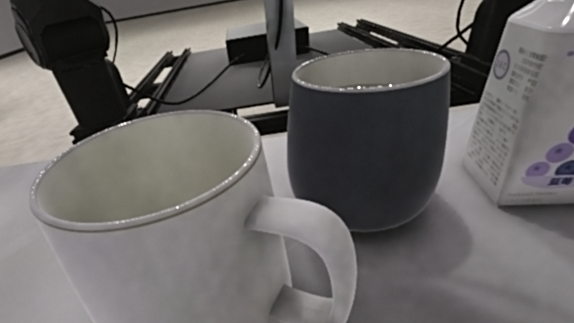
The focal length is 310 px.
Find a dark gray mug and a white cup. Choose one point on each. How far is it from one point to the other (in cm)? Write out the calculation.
Dark gray mug: pixel (363, 121), depth ≈ 14.4 cm
White cup: pixel (175, 303), depth ≈ 9.6 cm
Offset in the image plane ≈ 10.2 cm
Depth offset = 14.4 − 9.6 = 4.8 cm
Distance = √(offset in the image plane² + depth offset²) = √(10.2² + 4.8²) = 11.3 cm
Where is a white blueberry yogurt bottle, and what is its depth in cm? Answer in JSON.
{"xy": [558, 100], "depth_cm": 15.0}
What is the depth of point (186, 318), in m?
0.100
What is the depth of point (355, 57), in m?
0.198
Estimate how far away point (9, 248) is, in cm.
22.8
